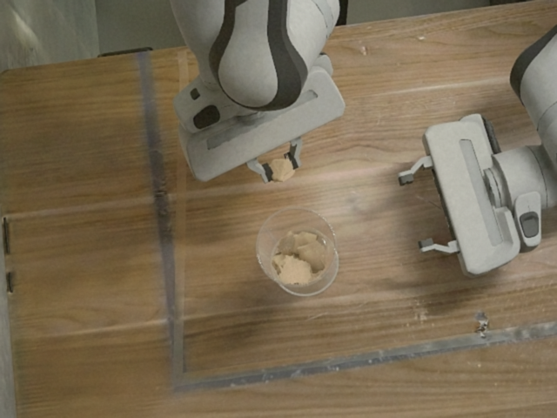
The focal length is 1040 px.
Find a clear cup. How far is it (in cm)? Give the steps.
Position in the image: (268, 235)
Opposite edges: (255, 246), (337, 246)
Size in pixels = 337 − 255 = 82 px
True size ≈ 9.4 cm
Depth = focal length × true size ÷ size in pixels = 1040 × 9.4 ÷ 82 = 119.2 cm
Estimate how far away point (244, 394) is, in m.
1.41
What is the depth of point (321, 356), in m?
1.42
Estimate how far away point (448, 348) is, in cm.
141.3
